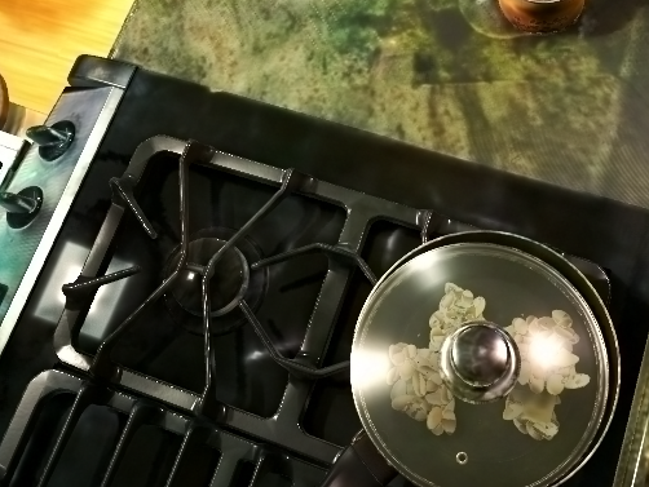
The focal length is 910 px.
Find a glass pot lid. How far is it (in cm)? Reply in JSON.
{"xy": [468, 328], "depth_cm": 64.8}
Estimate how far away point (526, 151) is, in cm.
84.2
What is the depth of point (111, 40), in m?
2.019
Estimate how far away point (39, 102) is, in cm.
198.4
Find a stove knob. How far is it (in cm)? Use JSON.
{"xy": [20, 213], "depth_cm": 89.6}
